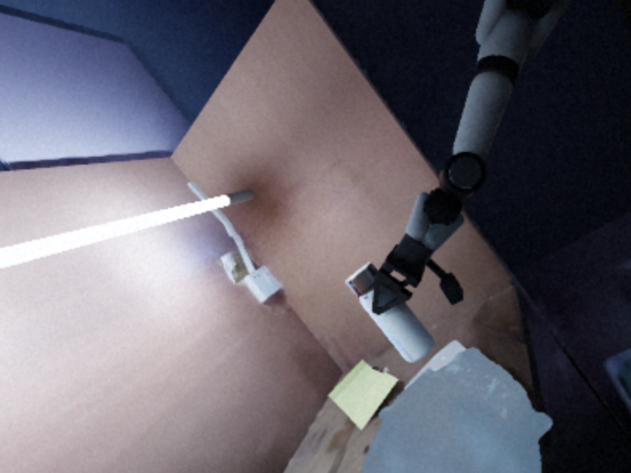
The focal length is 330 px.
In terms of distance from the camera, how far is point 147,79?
1.338 metres

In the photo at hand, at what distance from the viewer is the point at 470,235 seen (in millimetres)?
750

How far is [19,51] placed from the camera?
1040mm

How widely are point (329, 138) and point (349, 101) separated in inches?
3.80

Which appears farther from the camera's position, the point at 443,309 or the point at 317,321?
the point at 317,321

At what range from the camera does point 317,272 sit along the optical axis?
98.9 centimetres

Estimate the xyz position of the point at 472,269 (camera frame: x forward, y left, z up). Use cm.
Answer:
(76.8, -39.5, -8.1)

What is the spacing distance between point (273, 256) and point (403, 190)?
0.451 meters

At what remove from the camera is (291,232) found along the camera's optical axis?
0.992 metres

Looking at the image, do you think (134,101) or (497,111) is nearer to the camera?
(497,111)

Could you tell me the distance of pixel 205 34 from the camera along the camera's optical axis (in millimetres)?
1911

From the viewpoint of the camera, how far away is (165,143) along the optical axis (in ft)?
3.928

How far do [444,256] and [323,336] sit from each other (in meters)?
0.474

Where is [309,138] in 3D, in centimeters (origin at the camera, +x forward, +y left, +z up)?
(88.6, 0.2, 24.5)

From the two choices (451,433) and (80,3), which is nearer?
(451,433)

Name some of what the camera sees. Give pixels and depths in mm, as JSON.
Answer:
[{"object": "bottle", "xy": [408, 328], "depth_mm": 547}, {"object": "white wall socket", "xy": [265, 282], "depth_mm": 1025}]

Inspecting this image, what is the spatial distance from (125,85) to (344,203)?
854 millimetres

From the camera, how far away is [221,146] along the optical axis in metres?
1.023
